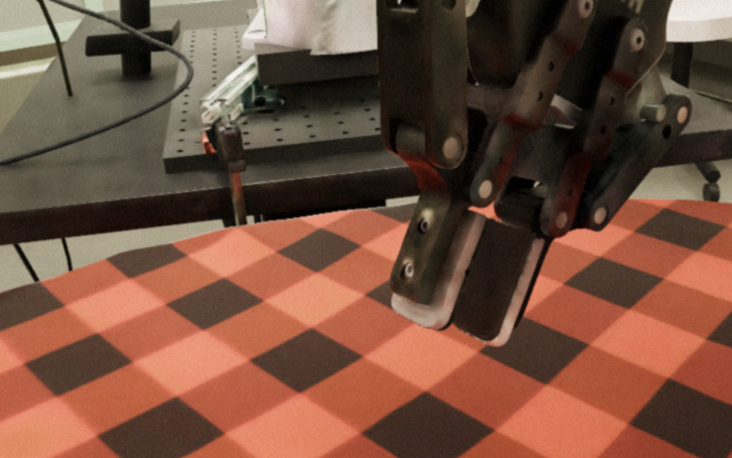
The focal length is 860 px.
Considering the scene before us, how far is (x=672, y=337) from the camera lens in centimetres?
41.7

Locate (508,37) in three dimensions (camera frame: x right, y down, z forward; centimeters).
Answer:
(3.9, -5.3, 23.9)

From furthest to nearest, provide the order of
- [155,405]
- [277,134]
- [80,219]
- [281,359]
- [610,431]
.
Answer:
[277,134] > [80,219] > [281,359] > [155,405] > [610,431]

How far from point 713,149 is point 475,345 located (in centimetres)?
33.8

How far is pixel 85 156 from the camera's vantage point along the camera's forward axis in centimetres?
68.7

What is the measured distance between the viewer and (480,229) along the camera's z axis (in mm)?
249

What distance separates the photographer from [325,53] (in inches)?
27.79

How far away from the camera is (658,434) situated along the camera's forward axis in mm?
352

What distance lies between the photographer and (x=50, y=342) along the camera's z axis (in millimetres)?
445

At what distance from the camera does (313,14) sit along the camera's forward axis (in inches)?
27.70

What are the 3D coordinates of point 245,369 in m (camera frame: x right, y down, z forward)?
(-0.058, 0.068, 0.413)

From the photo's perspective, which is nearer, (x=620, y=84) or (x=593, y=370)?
(x=620, y=84)

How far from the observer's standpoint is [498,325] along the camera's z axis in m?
0.266

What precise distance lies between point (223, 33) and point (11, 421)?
70.8 cm

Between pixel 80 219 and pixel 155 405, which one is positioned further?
pixel 80 219

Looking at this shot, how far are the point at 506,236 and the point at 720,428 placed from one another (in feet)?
0.501

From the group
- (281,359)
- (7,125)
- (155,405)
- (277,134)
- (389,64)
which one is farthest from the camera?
(7,125)

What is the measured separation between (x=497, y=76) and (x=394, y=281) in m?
0.067

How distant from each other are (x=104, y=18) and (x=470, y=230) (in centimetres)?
58.2

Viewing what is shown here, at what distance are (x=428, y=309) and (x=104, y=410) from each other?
203 millimetres

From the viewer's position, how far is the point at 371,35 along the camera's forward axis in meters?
0.705

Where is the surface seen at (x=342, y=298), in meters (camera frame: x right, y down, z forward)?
(-0.013, 0.038, 0.469)

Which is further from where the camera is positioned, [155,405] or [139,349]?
[139,349]
